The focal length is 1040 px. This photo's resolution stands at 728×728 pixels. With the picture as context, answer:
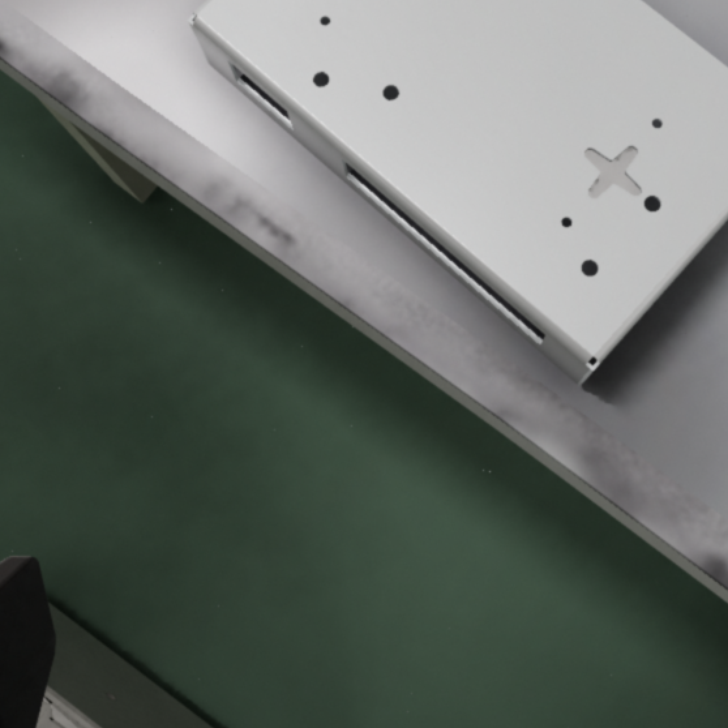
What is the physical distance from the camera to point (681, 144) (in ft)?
0.81

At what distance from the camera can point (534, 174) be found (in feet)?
0.82

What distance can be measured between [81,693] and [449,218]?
696mm

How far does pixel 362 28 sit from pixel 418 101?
25 millimetres

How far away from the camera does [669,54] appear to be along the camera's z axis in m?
0.25

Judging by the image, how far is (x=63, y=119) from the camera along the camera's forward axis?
92.3 cm

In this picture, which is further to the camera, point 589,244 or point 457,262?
point 457,262

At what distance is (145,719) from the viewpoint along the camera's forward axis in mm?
872

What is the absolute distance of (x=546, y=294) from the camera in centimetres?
24.4

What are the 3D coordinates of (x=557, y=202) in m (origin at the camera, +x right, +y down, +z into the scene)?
(0.047, -0.039, 0.247)

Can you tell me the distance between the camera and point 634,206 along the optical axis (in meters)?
0.25

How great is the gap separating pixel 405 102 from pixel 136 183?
87.1cm

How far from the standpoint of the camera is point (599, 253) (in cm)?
24.4

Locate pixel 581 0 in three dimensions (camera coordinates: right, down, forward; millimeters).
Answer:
(55, -92, 256)

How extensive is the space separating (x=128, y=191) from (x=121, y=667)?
1.583 ft

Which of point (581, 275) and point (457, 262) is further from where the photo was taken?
point (457, 262)
